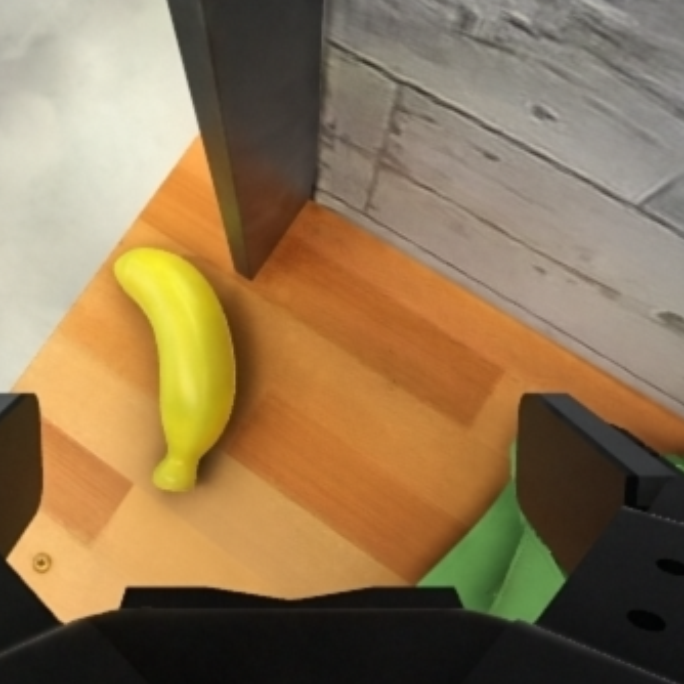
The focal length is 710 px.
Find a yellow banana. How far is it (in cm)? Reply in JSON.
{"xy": [205, 347], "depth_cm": 26.0}
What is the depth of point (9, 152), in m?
0.950
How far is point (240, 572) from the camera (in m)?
0.270
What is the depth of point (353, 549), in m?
0.269
